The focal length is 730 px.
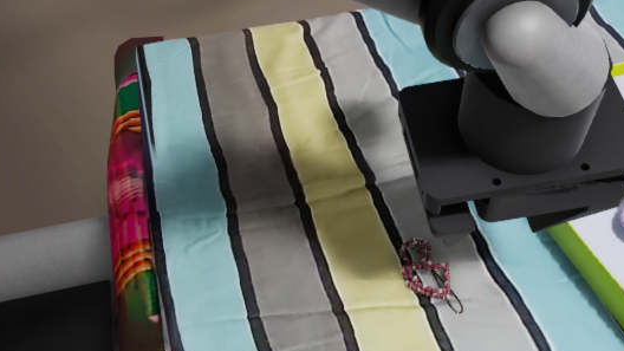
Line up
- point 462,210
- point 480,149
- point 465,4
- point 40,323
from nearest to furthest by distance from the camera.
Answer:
1. point 465,4
2. point 480,149
3. point 462,210
4. point 40,323

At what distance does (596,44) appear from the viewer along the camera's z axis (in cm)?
26.4

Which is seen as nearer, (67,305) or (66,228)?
(67,305)

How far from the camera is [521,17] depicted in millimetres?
224

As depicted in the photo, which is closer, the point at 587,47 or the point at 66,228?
the point at 587,47

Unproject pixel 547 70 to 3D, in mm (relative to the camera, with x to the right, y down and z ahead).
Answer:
(77, -35, 239)

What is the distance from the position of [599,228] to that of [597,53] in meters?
0.25

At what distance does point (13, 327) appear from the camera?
828 millimetres

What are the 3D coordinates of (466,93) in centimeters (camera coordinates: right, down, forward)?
(6.7, -3.5, 31.4)

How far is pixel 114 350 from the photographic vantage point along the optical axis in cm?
80.7

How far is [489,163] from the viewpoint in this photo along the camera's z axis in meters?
0.32

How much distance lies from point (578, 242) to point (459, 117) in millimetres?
157

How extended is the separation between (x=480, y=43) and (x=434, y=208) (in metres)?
0.10

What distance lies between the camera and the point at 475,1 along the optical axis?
22.6cm

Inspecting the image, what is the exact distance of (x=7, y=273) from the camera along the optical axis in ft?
2.94

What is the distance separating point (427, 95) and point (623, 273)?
0.663ft

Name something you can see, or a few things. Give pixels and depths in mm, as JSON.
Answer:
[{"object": "pink beaded hair accessory", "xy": [429, 267], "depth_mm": 456}]

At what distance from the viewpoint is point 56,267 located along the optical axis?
89.8 centimetres
